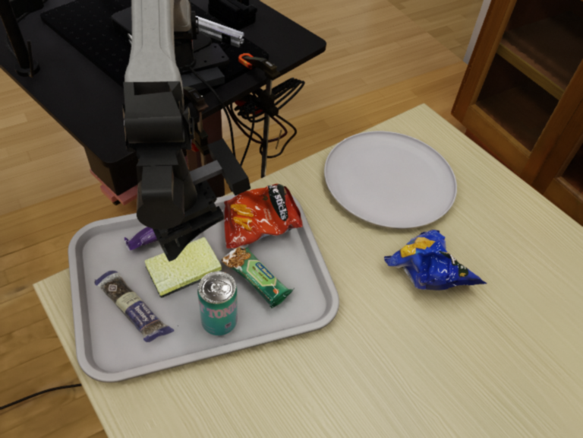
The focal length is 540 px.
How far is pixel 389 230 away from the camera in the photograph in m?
1.02

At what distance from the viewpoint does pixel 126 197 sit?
179.9cm

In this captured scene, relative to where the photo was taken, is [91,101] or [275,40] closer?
[91,101]

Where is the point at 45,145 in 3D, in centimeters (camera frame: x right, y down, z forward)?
(-95.5, -28.5, 210.4)

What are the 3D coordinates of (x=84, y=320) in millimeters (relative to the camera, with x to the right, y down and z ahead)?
(-322, 158, 841)

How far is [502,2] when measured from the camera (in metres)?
1.75

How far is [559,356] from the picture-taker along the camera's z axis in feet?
2.87

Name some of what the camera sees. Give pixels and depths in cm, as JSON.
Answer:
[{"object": "gray plate", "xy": [402, 179], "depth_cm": 109.5}, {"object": "green soda can", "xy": [224, 307], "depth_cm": 78.0}, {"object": "red chip bag", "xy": [253, 208], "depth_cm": 94.9}, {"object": "nut bar", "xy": [128, 303], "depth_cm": 85.2}, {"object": "green snack bar", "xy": [273, 288], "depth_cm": 88.4}, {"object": "blue chip bag", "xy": [422, 257], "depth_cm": 91.7}]

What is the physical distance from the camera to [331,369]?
83.4cm

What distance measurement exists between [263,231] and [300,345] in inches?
8.14

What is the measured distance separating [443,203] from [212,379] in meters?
0.56

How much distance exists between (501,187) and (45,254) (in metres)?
1.43

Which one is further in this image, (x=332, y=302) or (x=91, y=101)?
(x=91, y=101)

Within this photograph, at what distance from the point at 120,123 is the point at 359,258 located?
0.53 meters

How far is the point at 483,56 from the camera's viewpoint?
6.242ft

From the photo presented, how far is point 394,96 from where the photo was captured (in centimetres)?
243.1

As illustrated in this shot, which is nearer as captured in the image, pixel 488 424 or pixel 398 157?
pixel 488 424

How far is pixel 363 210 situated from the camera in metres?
1.04
